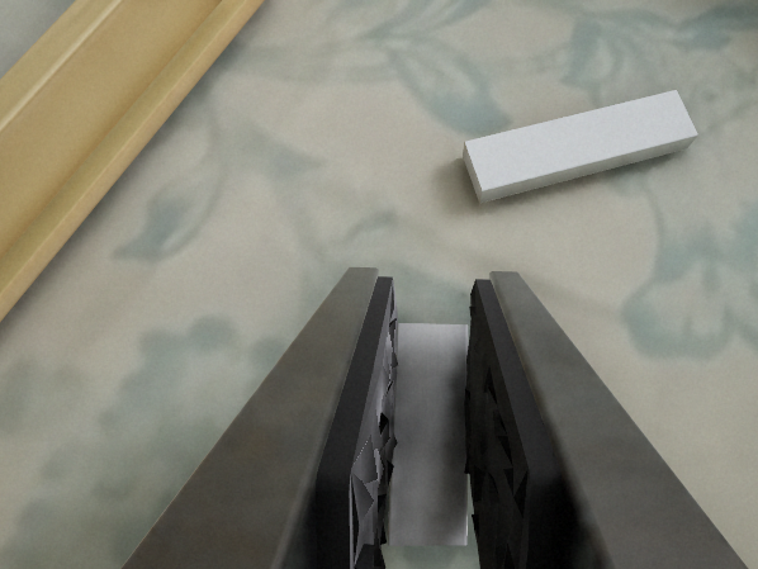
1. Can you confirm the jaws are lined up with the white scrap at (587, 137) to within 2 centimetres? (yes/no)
No.
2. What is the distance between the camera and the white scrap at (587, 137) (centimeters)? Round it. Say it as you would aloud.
Ten centimetres.
